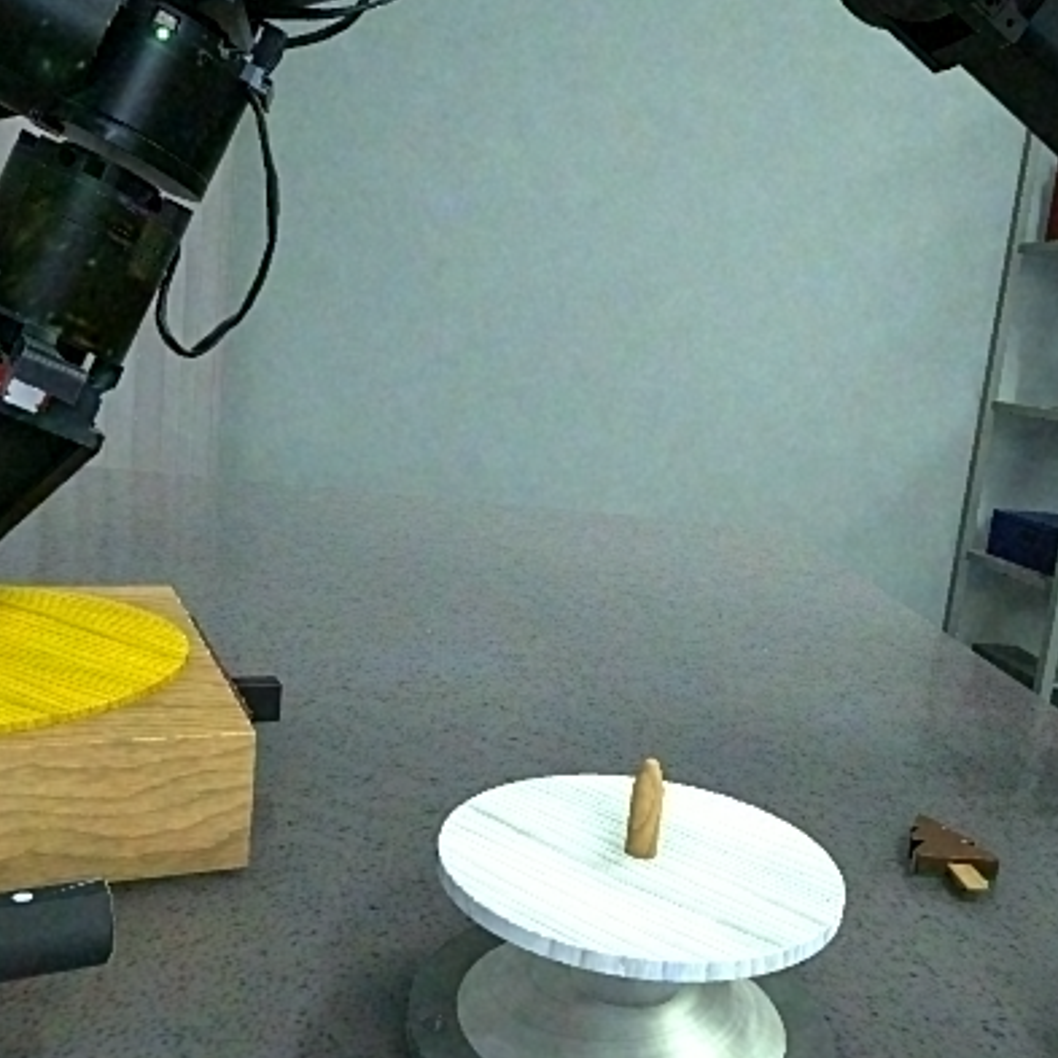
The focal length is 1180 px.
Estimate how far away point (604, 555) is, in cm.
93.4
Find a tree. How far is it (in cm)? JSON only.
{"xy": [954, 860], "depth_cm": 41.2}
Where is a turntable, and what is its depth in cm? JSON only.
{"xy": [679, 932], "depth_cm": 25.5}
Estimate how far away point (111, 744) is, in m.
0.336
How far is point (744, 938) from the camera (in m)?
0.255
